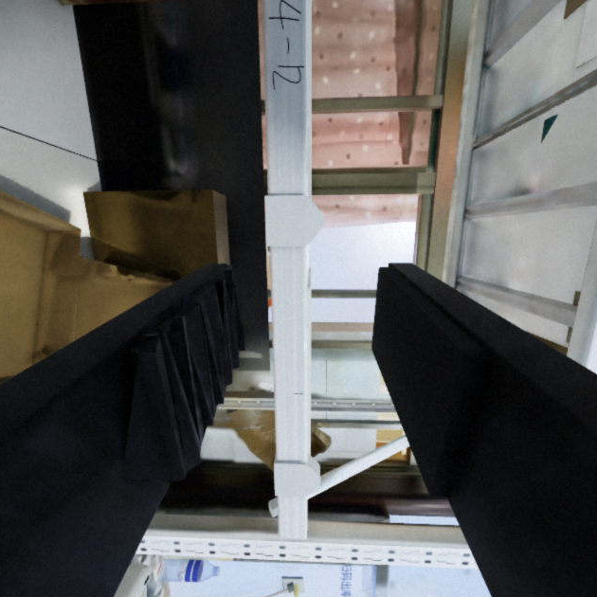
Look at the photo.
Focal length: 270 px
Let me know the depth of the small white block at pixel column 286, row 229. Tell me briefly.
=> Roughly 33.1cm from the viewpoint.
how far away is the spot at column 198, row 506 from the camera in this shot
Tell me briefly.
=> Around 105.1cm.
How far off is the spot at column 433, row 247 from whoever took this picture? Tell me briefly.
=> I'd estimate 91.0cm.
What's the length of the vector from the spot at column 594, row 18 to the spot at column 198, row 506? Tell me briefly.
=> They're about 161.3cm apart.
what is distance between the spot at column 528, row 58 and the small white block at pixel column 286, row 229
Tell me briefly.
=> I'd say 61.4cm.
